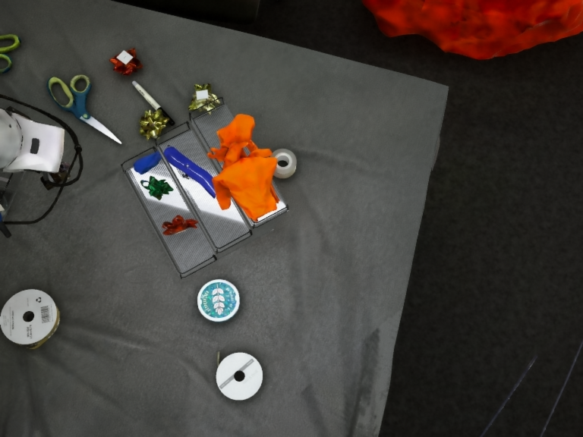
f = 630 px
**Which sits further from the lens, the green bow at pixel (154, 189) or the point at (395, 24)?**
The point at (395, 24).

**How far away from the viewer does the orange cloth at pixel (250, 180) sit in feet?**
Approx. 3.7 feet.

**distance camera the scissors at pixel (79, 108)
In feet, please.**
Approx. 4.2 feet.

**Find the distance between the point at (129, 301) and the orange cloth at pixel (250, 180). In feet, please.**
Approx. 1.1 feet.

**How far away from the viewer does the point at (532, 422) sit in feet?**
Approx. 6.0 feet.

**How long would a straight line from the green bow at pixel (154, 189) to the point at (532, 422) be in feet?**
Approx. 4.4 feet.

